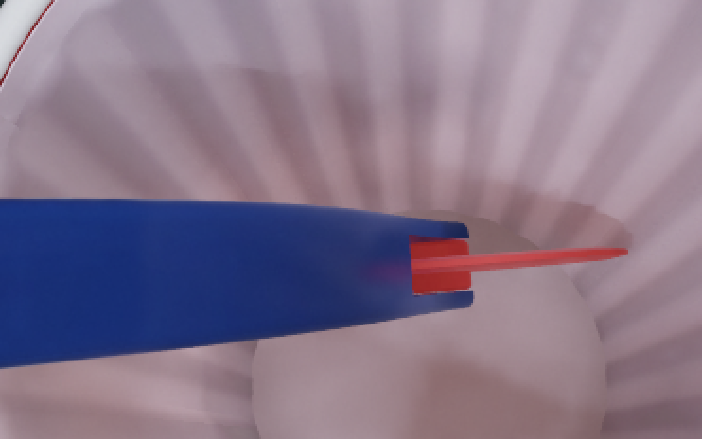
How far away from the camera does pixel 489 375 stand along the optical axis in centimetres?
23.1

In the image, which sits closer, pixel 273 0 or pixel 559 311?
pixel 273 0

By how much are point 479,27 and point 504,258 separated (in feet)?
0.10

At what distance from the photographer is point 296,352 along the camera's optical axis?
0.765 feet

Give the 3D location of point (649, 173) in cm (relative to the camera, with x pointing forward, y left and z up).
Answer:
(18.8, -4.1, 0.6)

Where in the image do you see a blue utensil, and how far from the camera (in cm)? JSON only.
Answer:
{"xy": [86, 280], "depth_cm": 10.6}

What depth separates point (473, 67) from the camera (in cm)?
18.7

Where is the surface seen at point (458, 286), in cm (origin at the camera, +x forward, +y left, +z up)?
(20.0, -1.6, -1.0)

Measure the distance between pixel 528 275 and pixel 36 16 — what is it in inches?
4.81

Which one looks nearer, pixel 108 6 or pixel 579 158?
pixel 108 6

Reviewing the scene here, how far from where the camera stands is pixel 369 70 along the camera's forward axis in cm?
18.8

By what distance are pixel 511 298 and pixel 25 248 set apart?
0.14 meters

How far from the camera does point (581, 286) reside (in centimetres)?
23.0

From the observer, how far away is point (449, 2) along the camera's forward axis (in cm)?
17.2

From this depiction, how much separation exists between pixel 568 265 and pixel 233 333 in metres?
0.12

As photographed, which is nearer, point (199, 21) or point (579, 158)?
point (199, 21)

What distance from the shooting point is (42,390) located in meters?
0.14

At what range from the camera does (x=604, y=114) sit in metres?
0.18
